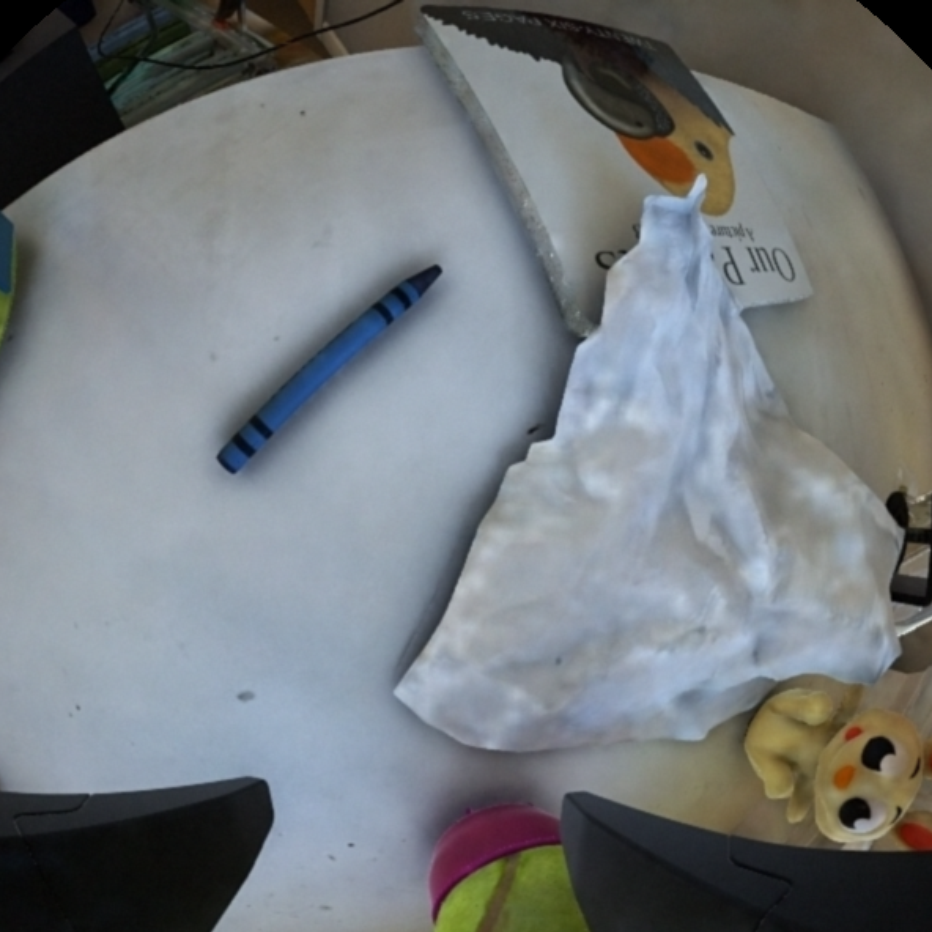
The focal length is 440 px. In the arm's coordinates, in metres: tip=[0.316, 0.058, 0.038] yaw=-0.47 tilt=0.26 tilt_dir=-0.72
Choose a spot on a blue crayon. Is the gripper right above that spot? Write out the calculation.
Blue crayon: pixel (279, 408)
Spot straight below the gripper: (382, 684)
Offset right in the picture ≈ -0.027 m
Offset up in the picture ≈ 0.080 m
Picture right, in the arm's axes = (cos(yaw), sin(yaw)) = (cos(-0.47), sin(-0.47)) = (0.892, -0.453)
Picture up, in the arm's axes = (-sin(yaw), cos(yaw)) = (0.453, 0.892)
Move = offset right × picture right + offset up × picture up = -0.027 × (0.892, -0.453) + 0.080 × (0.453, 0.892) = (0.012, 0.084) m
New position = tip + move = (0.316, 0.058) + (0.012, 0.084) = (0.328, 0.142) m
Distance to move = √(0.012² + 0.084²) = 0.085 m
Lined up (within 0.02 m)? 0.085 ≥ 0.02, so no
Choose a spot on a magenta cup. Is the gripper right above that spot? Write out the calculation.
Magenta cup: pixel (514, 828)
Spot straight below the gripper: (382, 684)
Offset right in the picture ≈ 0.035 m
Offset up in the picture ≈ -0.044 m
Picture right, in the arm's axes = (cos(yaw), sin(yaw)) = (cos(-0.47), sin(-0.47)) = (0.892, -0.453)
Picture up, in the arm's axes = (-sin(yaw), cos(yaw)) = (0.453, 0.892)
Move = offset right × picture right + offset up × picture up = 0.035 × (0.892, -0.453) + (-0.044) × (0.453, 0.892) = (0.011, -0.055) m
New position = tip + move = (0.316, 0.058) + (0.011, -0.055) = (0.327, 0.003) m
Distance to move = √(0.011² + (-0.055)²) = 0.056 m
Lined up (within 0.02 m)? 0.056 ≥ 0.02, so no
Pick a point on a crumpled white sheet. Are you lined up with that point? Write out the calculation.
Crumpled white sheet: pixel (765, 576)
Spot straight below the gripper: (382, 684)
Offset right in the picture ≈ 0.127 m
Offset up in the picture ≈ 0.030 m
Picture right, in the arm's axes = (cos(yaw), sin(yaw)) = (cos(-0.47), sin(-0.47)) = (0.892, -0.453)
Picture up, in the arm's axes = (-sin(yaw), cos(yaw)) = (0.453, 0.892)
Move = offset right × picture right + offset up × picture up = 0.127 × (0.892, -0.453) + 0.030 × (0.453, 0.892) = (0.127, -0.031) m
New position = tip + move = (0.316, 0.058) + (0.127, -0.031) = (0.443, 0.027) m
Distance to move = √(0.127² + (-0.031)²) = 0.131 m
Lined up (within 0.02 m)? 0.131 ≥ 0.02, so no
